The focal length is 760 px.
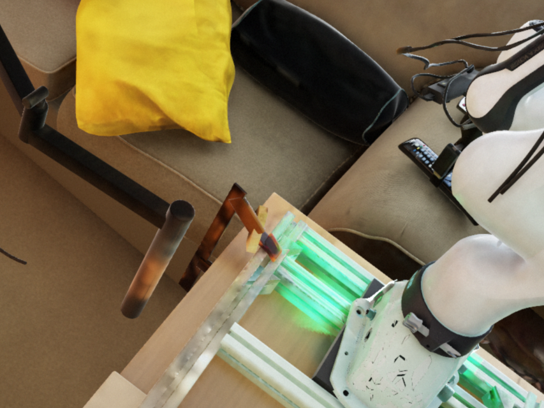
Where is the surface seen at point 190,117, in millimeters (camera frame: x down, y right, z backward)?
(-179, -169, -1565)

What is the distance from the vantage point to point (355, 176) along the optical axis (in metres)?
1.508

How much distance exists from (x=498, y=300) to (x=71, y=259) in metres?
1.231

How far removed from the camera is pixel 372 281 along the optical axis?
3.752 ft

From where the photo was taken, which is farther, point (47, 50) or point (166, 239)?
point (47, 50)

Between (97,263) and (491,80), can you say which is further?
(97,263)

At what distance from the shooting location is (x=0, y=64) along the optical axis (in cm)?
95.2

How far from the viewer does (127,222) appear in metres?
1.848

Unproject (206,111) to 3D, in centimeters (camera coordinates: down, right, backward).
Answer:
(-19.5, -13.8, -158.8)

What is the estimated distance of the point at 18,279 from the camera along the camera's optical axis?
70.20 inches

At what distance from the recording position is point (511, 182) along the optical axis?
76.8 centimetres

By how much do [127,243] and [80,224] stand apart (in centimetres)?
12.9

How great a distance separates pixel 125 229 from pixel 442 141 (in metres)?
0.809

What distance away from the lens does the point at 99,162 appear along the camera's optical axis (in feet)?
3.093

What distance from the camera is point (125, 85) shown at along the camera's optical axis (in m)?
1.495

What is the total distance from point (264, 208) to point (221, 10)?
71.1 cm

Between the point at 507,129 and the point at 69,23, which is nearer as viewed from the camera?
the point at 507,129
